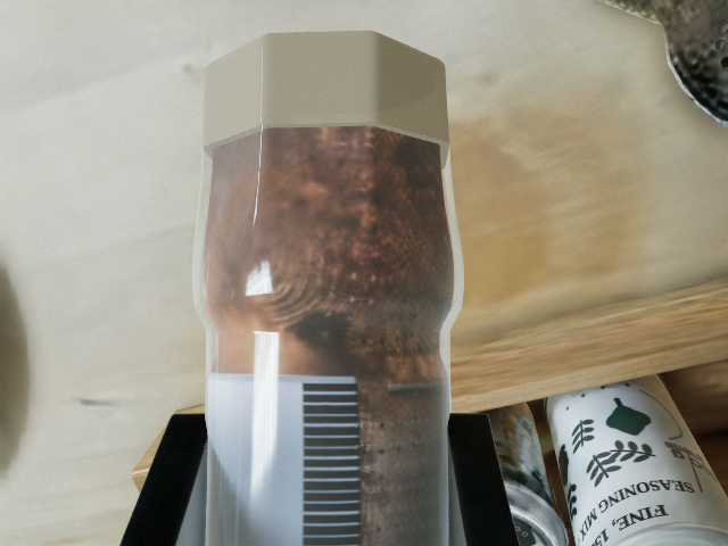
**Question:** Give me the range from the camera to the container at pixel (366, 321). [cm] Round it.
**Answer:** ~10 centimeters.

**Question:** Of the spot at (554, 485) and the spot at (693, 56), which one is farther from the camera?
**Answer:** The spot at (554, 485).

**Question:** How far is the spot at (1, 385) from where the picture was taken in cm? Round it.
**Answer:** ~35 centimeters.

